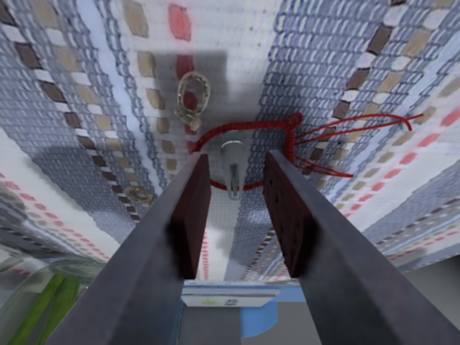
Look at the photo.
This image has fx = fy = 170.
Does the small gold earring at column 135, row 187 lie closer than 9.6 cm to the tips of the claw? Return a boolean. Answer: True
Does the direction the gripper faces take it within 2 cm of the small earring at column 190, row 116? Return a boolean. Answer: False
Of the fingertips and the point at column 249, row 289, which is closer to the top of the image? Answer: The fingertips.
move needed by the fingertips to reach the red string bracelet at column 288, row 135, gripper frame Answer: Right by 2.6 cm, up by 1.6 cm, forward by 1.1 cm.
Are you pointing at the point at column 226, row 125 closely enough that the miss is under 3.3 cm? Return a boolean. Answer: True
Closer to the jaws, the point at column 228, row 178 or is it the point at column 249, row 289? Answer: The point at column 228, row 178.
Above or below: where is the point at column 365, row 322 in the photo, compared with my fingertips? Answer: Below.
